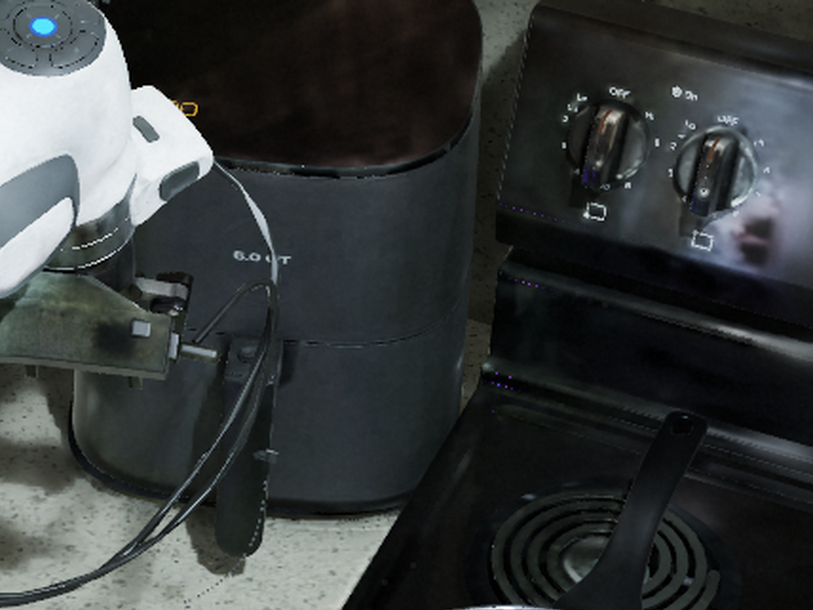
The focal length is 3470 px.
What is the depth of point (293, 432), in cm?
231.0
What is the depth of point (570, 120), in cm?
225.8
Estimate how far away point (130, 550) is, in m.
2.04
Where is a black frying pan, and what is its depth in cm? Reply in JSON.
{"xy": [631, 546], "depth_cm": 215.7}
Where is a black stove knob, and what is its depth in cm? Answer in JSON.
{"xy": [597, 143], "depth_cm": 221.7}
